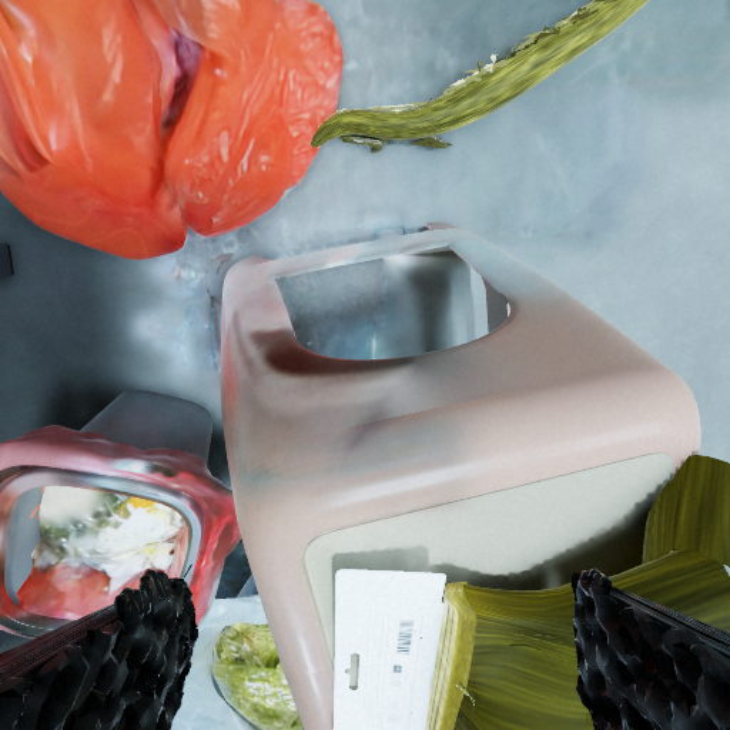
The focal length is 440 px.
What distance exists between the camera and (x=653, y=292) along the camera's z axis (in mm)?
754

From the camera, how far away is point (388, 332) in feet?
2.29

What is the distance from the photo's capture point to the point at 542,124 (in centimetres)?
62.7

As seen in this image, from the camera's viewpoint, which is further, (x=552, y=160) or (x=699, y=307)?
(x=699, y=307)

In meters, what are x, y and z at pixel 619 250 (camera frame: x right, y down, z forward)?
(0.410, -0.185, 0.715)

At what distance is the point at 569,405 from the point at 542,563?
0.297 ft

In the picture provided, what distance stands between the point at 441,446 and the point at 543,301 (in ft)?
0.57

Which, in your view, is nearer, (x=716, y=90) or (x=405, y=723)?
(x=405, y=723)

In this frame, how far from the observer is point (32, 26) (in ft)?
1.18

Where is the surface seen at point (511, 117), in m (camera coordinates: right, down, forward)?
(0.203, -0.344, 0.617)

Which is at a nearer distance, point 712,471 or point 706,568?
point 706,568

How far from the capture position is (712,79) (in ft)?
2.12

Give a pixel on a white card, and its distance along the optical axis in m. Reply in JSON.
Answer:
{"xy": [389, 622], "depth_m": 0.225}

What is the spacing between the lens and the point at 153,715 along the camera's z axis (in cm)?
6.3

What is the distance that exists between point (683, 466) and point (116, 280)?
64.8cm

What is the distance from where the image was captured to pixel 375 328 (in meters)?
0.69

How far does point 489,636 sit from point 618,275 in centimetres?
68.5

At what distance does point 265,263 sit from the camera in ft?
1.84

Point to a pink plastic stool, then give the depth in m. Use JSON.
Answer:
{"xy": [341, 472], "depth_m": 0.215}
